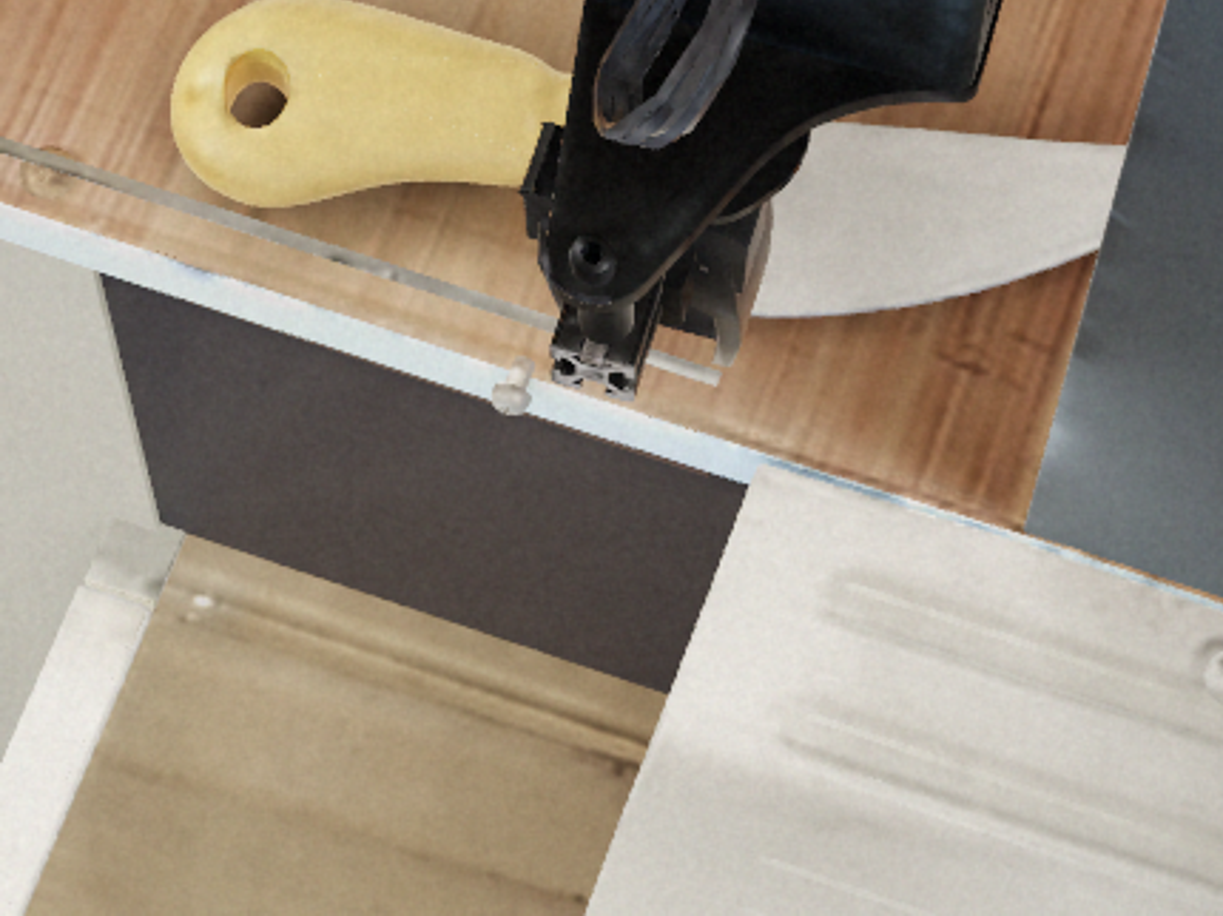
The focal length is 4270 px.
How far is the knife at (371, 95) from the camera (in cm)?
56.3
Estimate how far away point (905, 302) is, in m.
0.572
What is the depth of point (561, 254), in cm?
48.2
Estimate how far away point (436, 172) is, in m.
0.567
